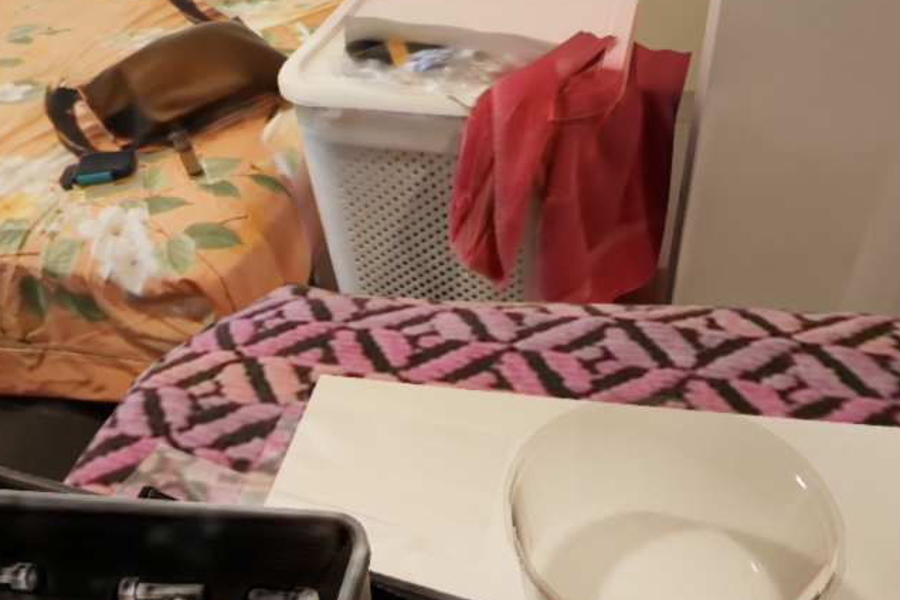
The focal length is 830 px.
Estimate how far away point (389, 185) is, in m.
1.062
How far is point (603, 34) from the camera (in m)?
1.037
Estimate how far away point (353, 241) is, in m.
1.153
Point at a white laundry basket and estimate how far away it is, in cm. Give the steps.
Position in the image: (401, 148)
Edge pixels: (302, 140), (593, 140)
Size in the image = 593 - 302 = 291 px
True size: about 36.5 cm
Depth = focal length * true size / size in the image = 830 * 36.5 / 291 = 104.1 cm
